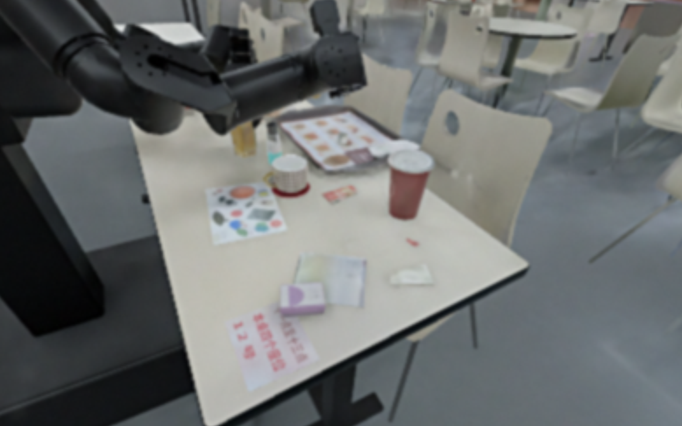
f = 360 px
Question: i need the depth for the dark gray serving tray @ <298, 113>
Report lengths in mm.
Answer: 1203 mm.

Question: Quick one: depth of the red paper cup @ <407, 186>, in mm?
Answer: It's roughly 707 mm from the lens.

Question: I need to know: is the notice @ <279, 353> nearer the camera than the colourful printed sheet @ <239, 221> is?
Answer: Yep

